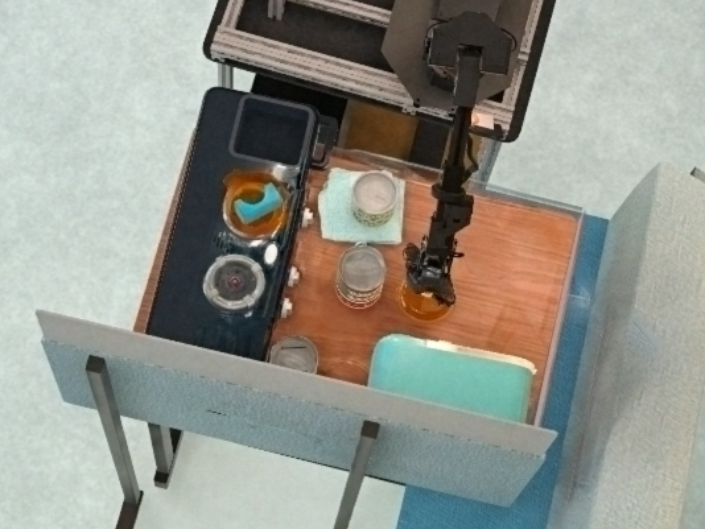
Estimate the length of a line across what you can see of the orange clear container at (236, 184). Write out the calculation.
Real size ≈ 9.3 cm
Edges: (253, 171), (260, 235)
Size in pixels = sqrt((260 - 253)^2 + (235 - 171)^2) = 64 px
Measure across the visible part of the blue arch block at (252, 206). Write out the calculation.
Real size ≈ 6.5 cm
Edges: (237, 214), (278, 193)
Size in pixels = sqrt((278 - 237)^2 + (214 - 193)^2) = 46 px
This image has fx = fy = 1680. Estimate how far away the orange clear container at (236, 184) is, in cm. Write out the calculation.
Distance from the camera = focal length * real size / size in pixels = 1680 * 9.3 / 64 = 244.1 cm
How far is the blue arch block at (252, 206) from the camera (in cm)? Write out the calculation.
Distance from the camera = focal length * real size / size in pixels = 1680 * 6.5 / 46 = 237.4 cm
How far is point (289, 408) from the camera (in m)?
2.22
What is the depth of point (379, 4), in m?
2.58
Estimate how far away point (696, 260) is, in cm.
235.9
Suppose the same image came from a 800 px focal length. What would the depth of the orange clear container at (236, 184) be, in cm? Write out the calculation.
Distance from the camera = focal length * real size / size in pixels = 800 * 9.3 / 64 = 116.3 cm
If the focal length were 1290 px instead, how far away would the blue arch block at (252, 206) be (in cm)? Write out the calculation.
Distance from the camera = focal length * real size / size in pixels = 1290 * 6.5 / 46 = 182.3 cm
